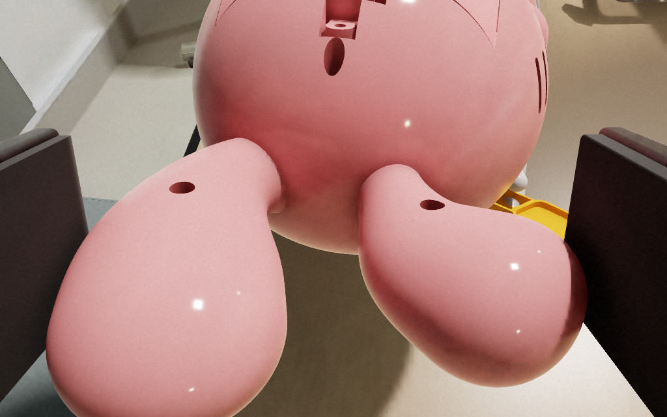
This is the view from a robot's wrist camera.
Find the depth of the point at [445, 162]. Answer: ~10.6 cm.
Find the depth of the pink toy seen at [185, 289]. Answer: ~7.1 cm.
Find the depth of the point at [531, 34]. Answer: ~11.7 cm.
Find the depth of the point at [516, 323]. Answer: ~7.3 cm.
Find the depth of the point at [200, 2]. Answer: ~162.1 cm.
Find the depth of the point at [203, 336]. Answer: ~6.9 cm.
